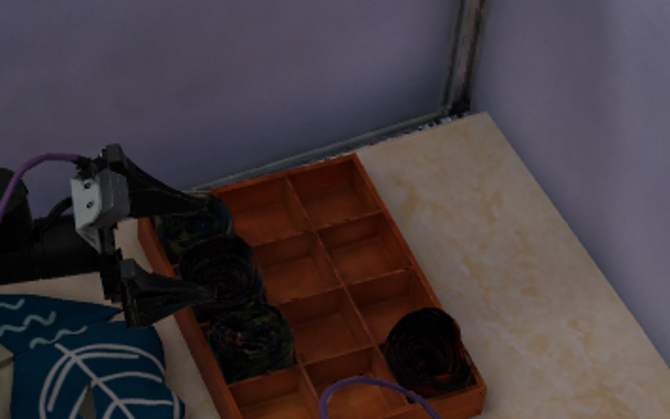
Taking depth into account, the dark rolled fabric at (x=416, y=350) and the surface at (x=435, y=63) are 46cm apart.
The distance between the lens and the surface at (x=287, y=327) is 232cm.
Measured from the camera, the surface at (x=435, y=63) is 265cm away.
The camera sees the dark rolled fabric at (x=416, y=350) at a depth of 233cm.
